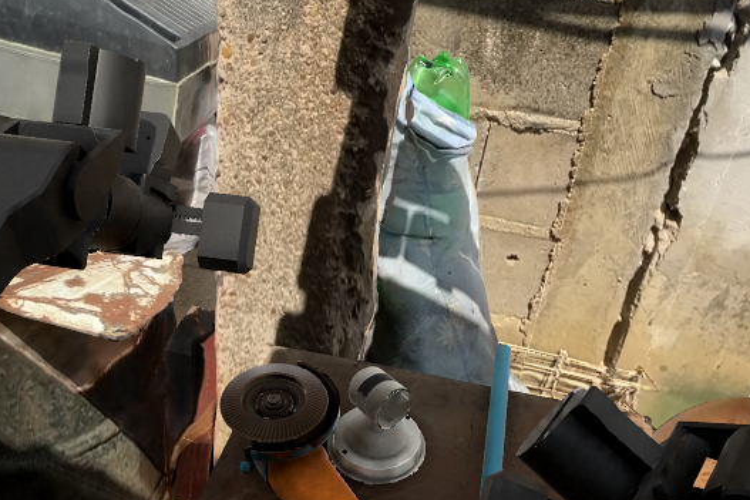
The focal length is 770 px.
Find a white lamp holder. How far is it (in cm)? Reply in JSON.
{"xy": [393, 440], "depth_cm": 85.8}
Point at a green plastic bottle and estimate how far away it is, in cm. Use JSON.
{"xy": [447, 86], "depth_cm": 109.7}
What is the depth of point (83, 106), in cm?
50.1
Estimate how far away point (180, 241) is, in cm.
104.5
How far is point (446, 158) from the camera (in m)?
1.157
